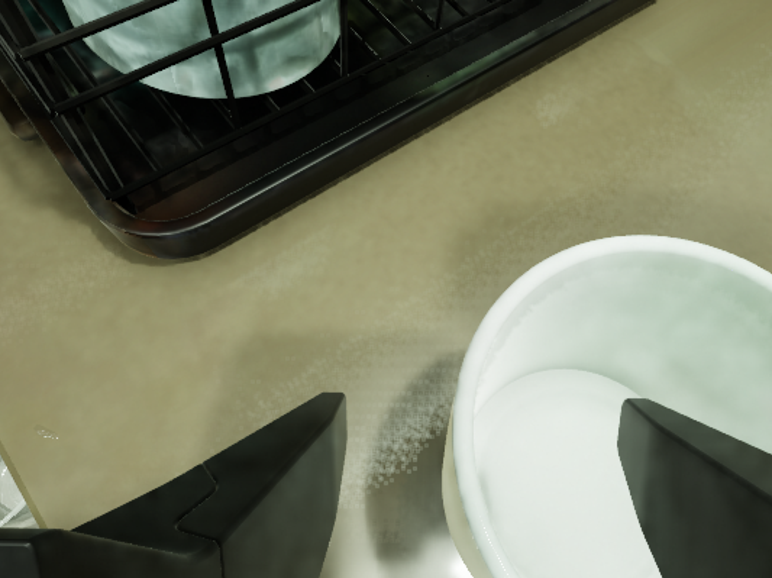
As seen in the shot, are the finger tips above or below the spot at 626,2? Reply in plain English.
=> In the shot, the finger tips are below the spot at 626,2.
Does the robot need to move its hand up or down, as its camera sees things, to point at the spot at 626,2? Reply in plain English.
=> Up in the wrist-cam view.
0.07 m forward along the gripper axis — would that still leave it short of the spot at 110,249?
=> yep
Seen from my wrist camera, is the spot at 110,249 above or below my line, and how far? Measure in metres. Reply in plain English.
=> About 0.01 m up.
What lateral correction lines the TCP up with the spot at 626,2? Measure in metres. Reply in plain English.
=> From here, 0.07 m right.
